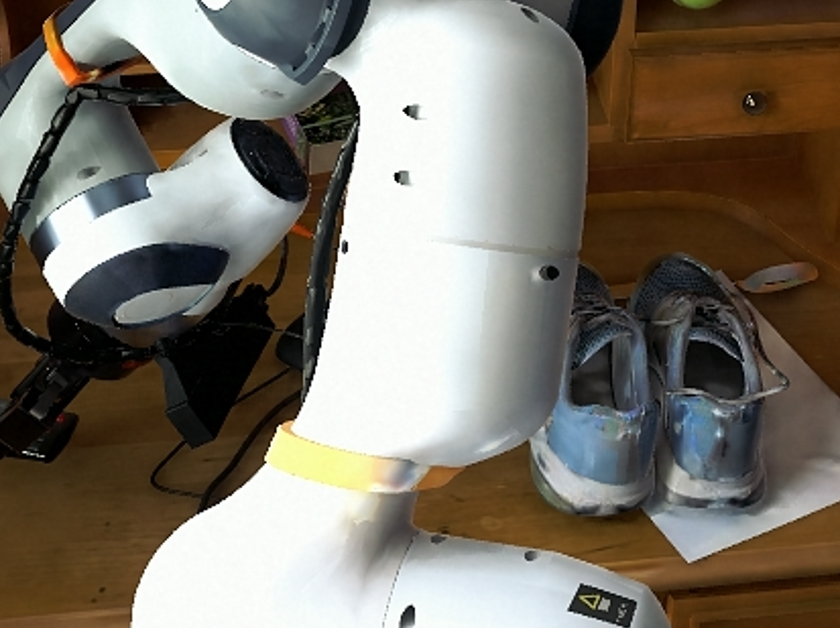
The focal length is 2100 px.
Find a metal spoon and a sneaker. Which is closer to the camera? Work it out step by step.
Metal spoon: at (784, 275), depth ≈ 185.9 cm
Sneaker: at (696, 311), depth ≈ 164.9 cm
Compare the depths: 164.9 < 185.9
Closer to the camera: sneaker
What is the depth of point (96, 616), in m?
1.499
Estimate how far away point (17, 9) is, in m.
1.719
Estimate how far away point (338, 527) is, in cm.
92.8
